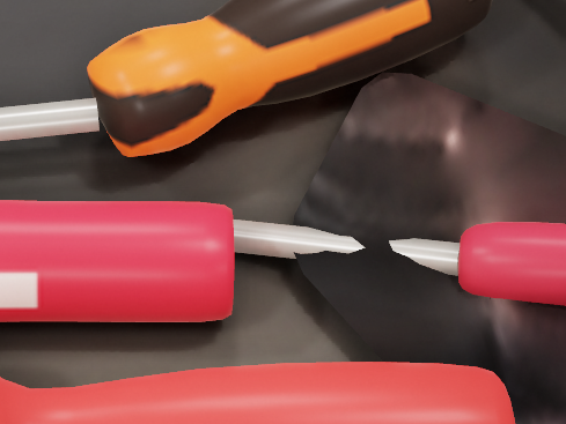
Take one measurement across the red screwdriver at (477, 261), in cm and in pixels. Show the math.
True size ≈ 1.4 cm
Opposite edges: (476, 294), (479, 224)
Size in the image = √((479 - 476)² + (294 - 224)²) = 70 px
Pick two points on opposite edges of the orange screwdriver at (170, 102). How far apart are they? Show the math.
True size ≈ 2.5 cm
Opposite edges: (145, 28), (185, 144)
Size in the image = √((185 - 145)² + (144 - 28)²) = 123 px
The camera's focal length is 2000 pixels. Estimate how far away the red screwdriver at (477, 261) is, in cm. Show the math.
Depth = focal length · true size / size in the image = 2000 · 1.4 / 70 = 40.0 cm
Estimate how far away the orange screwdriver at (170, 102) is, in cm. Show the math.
Depth = focal length · true size / size in the image = 2000 · 2.5 / 123 = 40.7 cm
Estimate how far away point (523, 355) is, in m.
0.383
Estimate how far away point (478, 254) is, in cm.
38.7
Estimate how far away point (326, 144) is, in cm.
42.3
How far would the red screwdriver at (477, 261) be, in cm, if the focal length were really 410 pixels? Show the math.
Depth = focal length · true size / size in the image = 410 · 1.4 / 70 = 8.2 cm
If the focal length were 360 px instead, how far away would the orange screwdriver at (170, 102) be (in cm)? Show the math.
Depth = focal length · true size / size in the image = 360 · 2.5 / 123 = 7.3 cm
